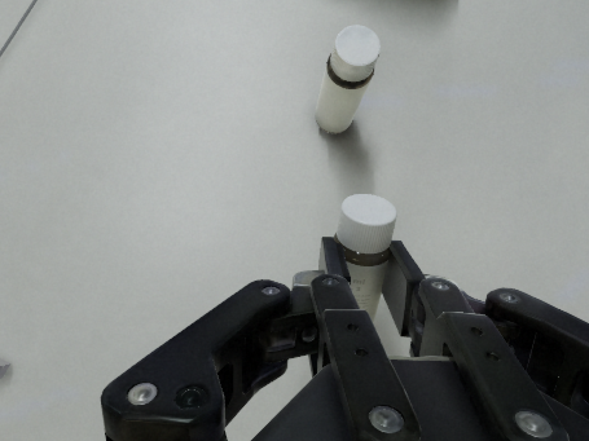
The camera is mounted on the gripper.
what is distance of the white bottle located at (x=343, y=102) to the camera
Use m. 0.216 m
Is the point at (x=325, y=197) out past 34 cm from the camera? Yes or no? no
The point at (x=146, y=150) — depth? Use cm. 25.2 cm
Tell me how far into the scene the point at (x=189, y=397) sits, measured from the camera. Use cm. 7.9 cm
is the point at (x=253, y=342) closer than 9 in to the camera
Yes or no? yes
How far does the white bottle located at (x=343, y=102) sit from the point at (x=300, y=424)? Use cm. 17.2 cm
